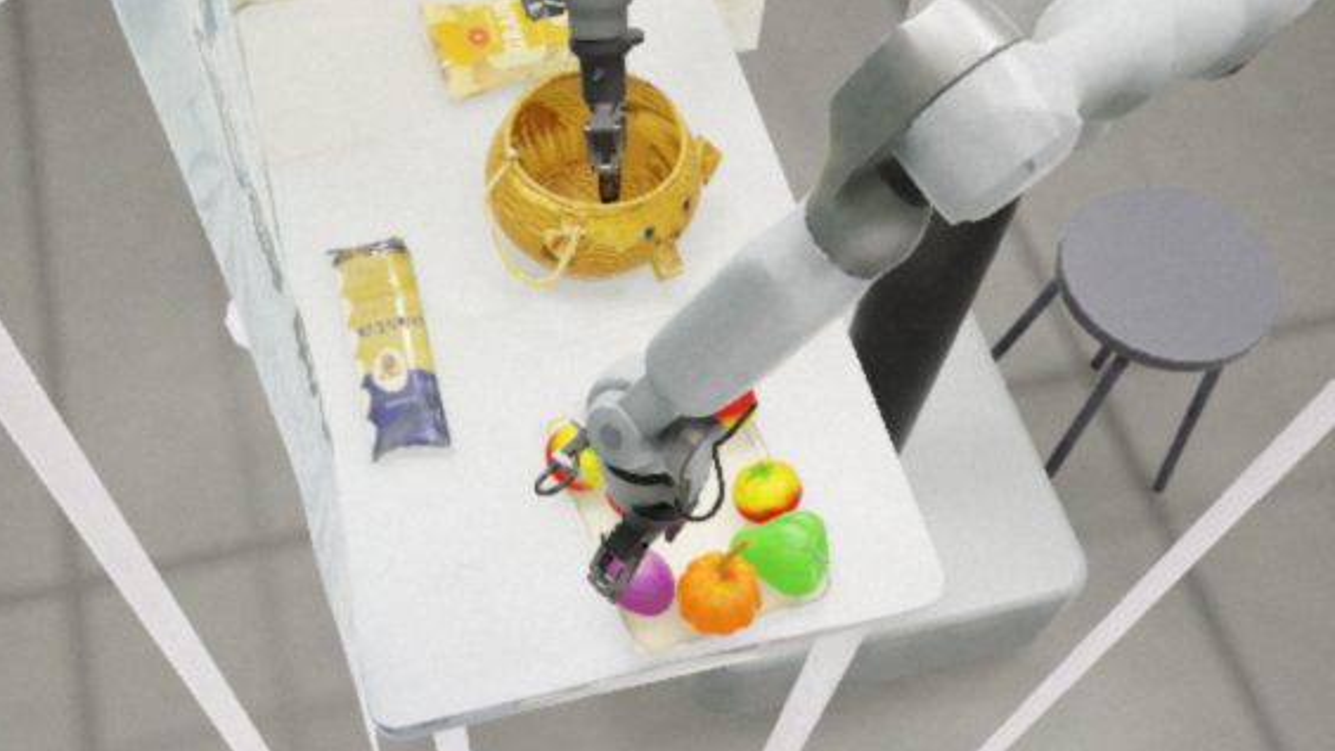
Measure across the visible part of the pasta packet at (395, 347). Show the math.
Actual span ≈ 8.5 cm
Edge pixels: (355, 357), (430, 340)
Span in the image = √((430 - 355)² + (357 - 340)²) = 77 px
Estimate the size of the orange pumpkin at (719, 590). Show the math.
Actual span ≈ 8.3 cm
Edge pixels: (677, 601), (759, 581)
Span in the image = √((759 - 677)² + (601 - 581)²) = 84 px
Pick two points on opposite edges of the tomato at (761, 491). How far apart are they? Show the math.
Actual span ≈ 7.0 cm
Edge pixels: (734, 504), (797, 475)
Span in the image = √((797 - 734)² + (504 - 475)²) = 69 px
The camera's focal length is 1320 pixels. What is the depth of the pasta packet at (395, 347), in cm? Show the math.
Depth = focal length × actual span / span in the image = 1320 × 8.5 / 77 = 145.7 cm
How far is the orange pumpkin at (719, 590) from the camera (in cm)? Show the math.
Depth = focal length × actual span / span in the image = 1320 × 8.3 / 84 = 130.4 cm
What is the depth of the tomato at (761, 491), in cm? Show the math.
Depth = focal length × actual span / span in the image = 1320 × 7.0 / 69 = 133.9 cm
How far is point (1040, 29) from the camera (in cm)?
82.2
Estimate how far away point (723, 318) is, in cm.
88.1
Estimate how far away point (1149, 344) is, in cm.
183.7
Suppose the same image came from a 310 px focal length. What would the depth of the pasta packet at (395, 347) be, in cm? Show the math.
Depth = focal length × actual span / span in the image = 310 × 8.5 / 77 = 34.2 cm
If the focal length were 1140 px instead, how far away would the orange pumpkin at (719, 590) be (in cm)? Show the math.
Depth = focal length × actual span / span in the image = 1140 × 8.3 / 84 = 112.6 cm
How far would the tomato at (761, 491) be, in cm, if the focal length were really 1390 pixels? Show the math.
Depth = focal length × actual span / span in the image = 1390 × 7.0 / 69 = 141.0 cm
